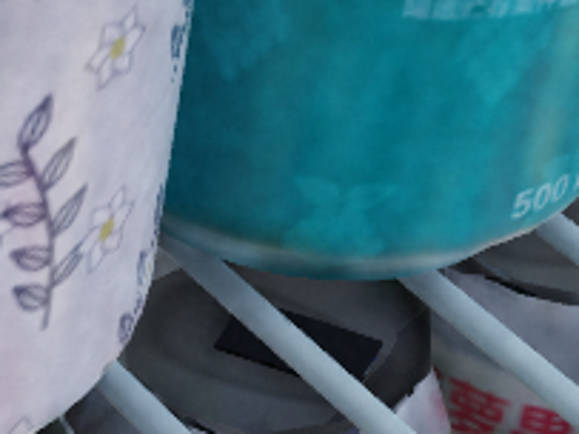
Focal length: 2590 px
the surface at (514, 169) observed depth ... 26 cm
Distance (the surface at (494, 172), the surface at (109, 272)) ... 5 cm
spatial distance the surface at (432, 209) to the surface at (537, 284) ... 19 cm
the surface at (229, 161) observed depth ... 25 cm
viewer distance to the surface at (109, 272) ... 23 cm
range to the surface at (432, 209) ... 25 cm
